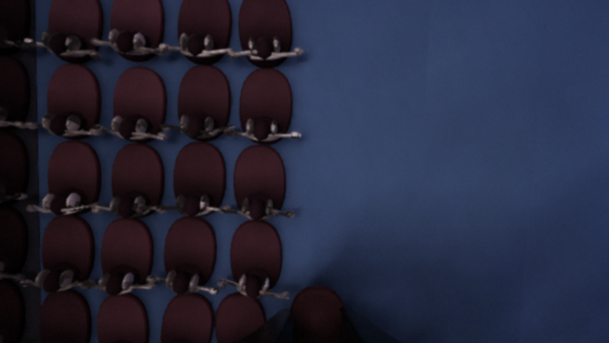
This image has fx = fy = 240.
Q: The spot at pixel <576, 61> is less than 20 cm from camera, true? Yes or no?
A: Yes.
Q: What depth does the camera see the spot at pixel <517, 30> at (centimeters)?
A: I'd estimate 11.2 cm.
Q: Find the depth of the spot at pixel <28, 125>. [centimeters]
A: That's 11.9 cm.
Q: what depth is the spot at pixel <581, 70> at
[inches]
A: About 4.4 in from the camera.
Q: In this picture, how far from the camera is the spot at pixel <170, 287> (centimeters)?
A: 11.6 cm or so.
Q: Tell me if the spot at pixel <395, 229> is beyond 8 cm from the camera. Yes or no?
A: Yes.
